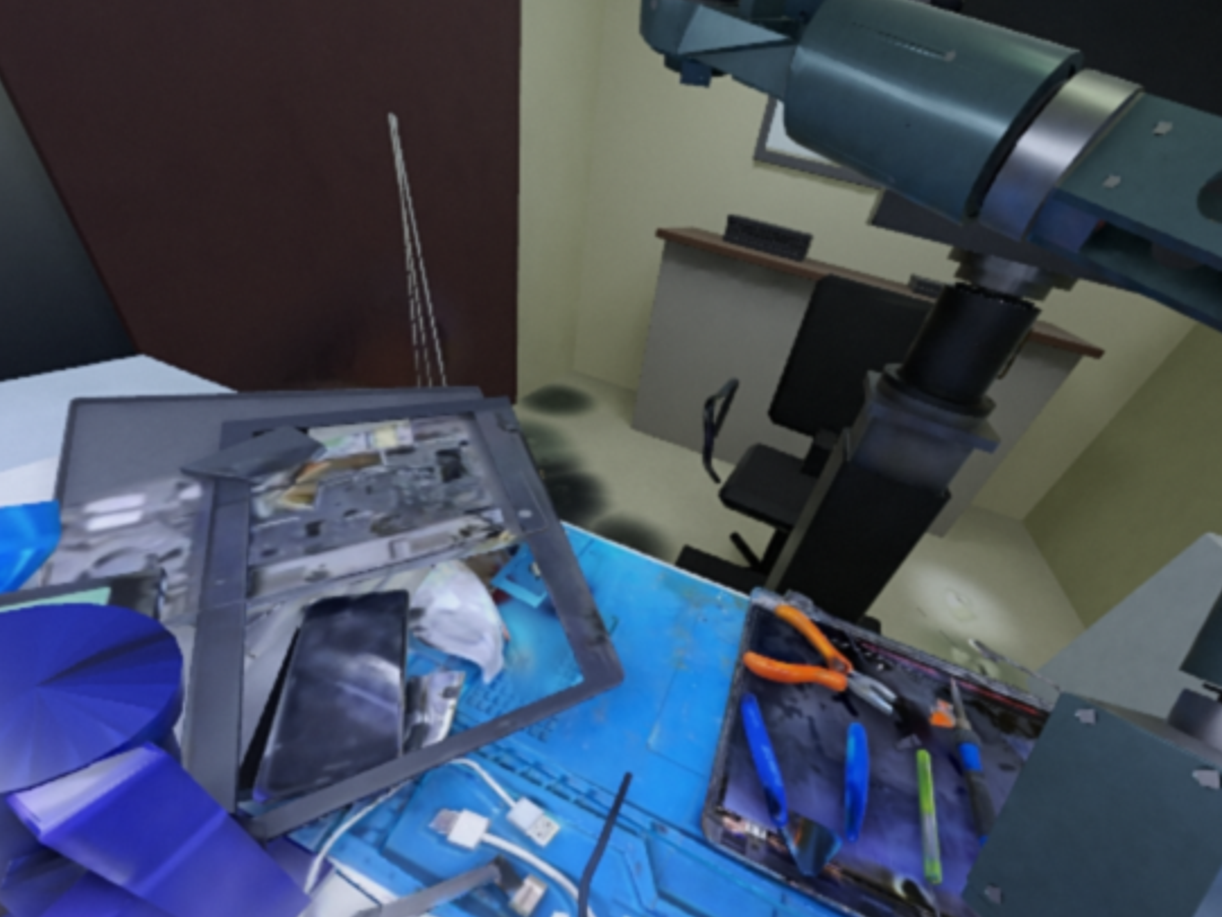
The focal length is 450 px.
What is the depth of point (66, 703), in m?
0.118
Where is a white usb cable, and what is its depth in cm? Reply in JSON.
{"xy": [455, 827], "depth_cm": 25.2}
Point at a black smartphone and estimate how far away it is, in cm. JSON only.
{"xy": [324, 712], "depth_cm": 26.4}
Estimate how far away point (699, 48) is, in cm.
21.9
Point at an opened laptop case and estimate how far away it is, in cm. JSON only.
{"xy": [335, 498], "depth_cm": 37.3}
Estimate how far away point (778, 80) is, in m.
0.205
